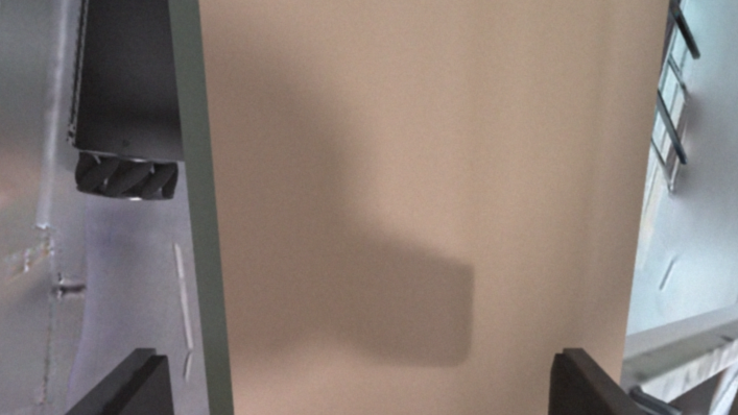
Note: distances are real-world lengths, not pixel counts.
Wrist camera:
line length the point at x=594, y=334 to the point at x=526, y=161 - 84 millimeters
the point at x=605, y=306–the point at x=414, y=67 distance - 126 millimeters
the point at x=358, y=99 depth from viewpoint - 82 millimeters
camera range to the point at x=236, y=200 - 71 millimeters
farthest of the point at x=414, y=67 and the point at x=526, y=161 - the point at x=526, y=161
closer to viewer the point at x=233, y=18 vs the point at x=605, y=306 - the point at x=233, y=18
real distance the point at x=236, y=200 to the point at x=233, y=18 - 27 millimeters
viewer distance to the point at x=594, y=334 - 162 millimeters
